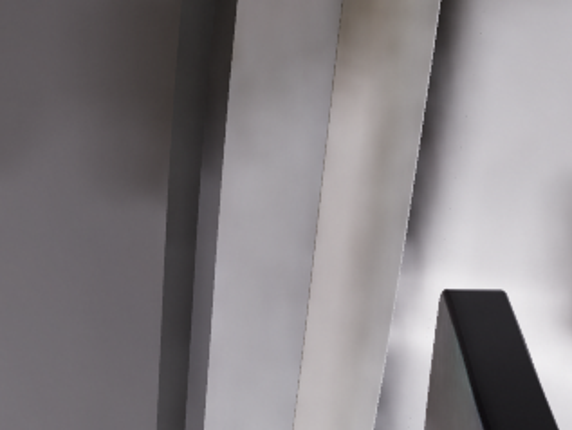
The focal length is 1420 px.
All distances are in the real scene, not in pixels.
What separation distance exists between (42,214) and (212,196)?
0.086 ft

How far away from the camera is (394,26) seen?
5.76 inches

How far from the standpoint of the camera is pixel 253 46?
0.15 metres

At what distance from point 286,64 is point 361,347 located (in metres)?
0.04

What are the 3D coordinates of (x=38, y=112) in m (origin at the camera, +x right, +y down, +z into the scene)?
(-0.029, -0.012, 0.164)

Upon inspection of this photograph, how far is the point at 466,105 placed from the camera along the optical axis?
0.513ft

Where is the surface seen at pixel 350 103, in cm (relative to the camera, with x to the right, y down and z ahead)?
(0.7, -1.2, 15.1)

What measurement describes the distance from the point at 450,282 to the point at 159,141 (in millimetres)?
39

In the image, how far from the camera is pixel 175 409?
0.17m

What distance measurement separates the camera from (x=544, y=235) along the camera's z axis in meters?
0.16

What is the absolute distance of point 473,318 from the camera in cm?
14.3

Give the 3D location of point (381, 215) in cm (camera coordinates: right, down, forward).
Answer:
(1.0, 0.0, 15.9)

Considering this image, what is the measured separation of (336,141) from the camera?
0.504 ft

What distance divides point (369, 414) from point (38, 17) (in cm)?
6.3

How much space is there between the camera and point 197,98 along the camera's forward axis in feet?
0.49

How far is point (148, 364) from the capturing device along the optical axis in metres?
0.17
